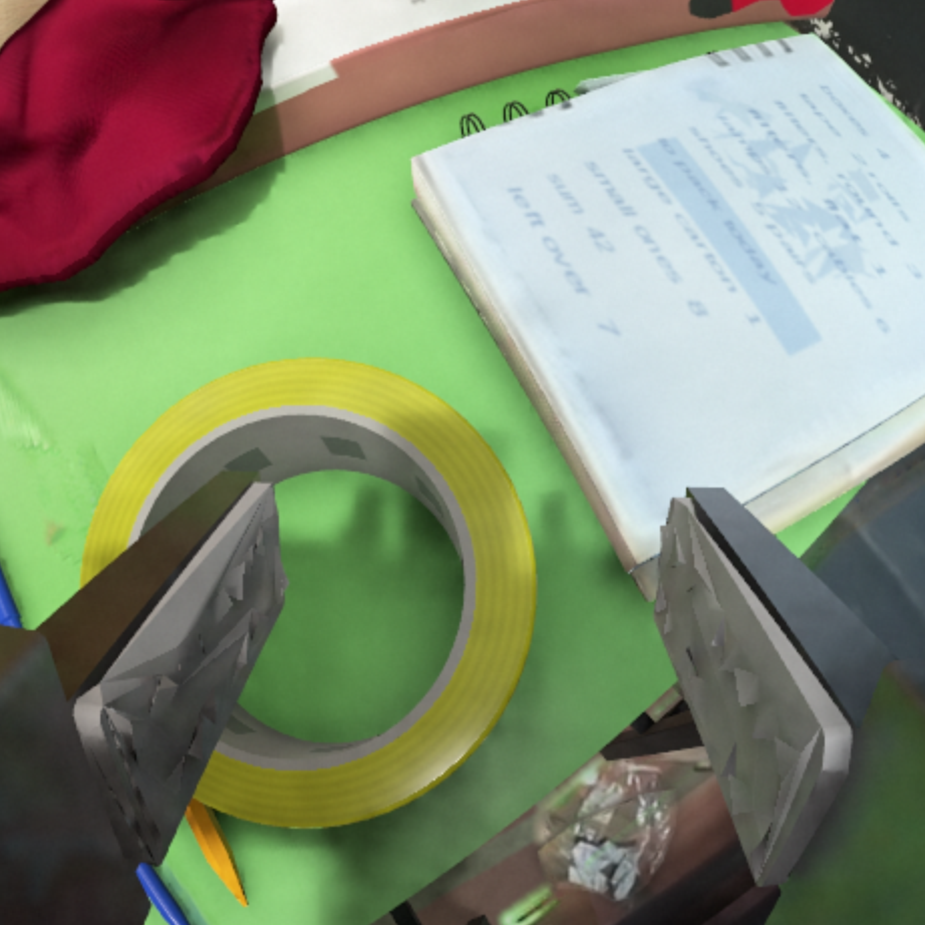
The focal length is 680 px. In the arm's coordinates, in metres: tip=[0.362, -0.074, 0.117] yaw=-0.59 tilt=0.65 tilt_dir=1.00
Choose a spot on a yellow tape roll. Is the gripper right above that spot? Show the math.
Yellow tape roll: pixel (320, 422)
Going straight down, the gripper lands at: (474, 616)
Error right in the image ≈ -0.039 m
Error up in the image ≈ 0.045 m
Image right, in the arm's axes = (cos(yaw), sin(yaw)) = (cos(-0.59), sin(-0.59)) = (0.831, -0.556)
Image up, in the arm's axes = (-sin(yaw), cos(yaw)) = (0.556, 0.831)
Move = error right * image right + error up * image up = -0.039 * (0.831, -0.556) + 0.045 * (0.556, 0.831) = (-0.007, 0.059) m
New position = tip + move = (0.362, -0.074) + (-0.007, 0.059) = (0.355, -0.015) m
Length of the move = sqrt((-0.007)^2 + 0.059^2) = 0.059 m
Lined up (within 0.02 m)? 0.059 >= 0.02, so no
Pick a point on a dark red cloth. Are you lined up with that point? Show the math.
Dark red cloth: pixel (133, 79)
Going straight down, the gripper lands at: (474, 616)
Error right in the image ≈ -0.112 m
Error up in the image ≈ 0.150 m
Image right, in the arm's axes = (cos(yaw), sin(yaw)) = (cos(-0.59), sin(-0.59)) = (0.831, -0.556)
Image up, in the arm's axes = (-sin(yaw), cos(yaw)) = (0.556, 0.831)
Move = error right * image right + error up * image up = -0.112 * (0.831, -0.556) + 0.150 * (0.556, 0.831) = (-0.010, 0.187) m
New position = tip + move = (0.362, -0.074) + (-0.010, 0.187) = (0.352, 0.113) m
Length of the move = sqrt((-0.010)^2 + 0.187^2) = 0.187 m
Lined up (within 0.02 m)? 0.187 >= 0.02, so no
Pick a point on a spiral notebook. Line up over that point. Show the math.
Spiral notebook: pixel (673, 223)
Going straight down, the gripper lands at: (474, 616)
Error right in the image ≈ 0.059 m
Error up in the image ≈ 0.125 m
Image right, in the arm's axes = (cos(yaw), sin(yaw)) = (cos(-0.59), sin(-0.59)) = (0.831, -0.556)
Image up, in the arm's axes = (-sin(yaw), cos(yaw)) = (0.556, 0.831)
Move = error right * image right + error up * image up = 0.059 * (0.831, -0.556) + 0.125 * (0.556, 0.831) = (0.119, 0.071) m
New position = tip + move = (0.362, -0.074) + (0.119, 0.071) = (0.481, -0.003) m
Length of the move = sqrt(0.119^2 + 0.071^2) = 0.139 m
Already lined up (within 0.02 m)? 0.139 >= 0.02, so no
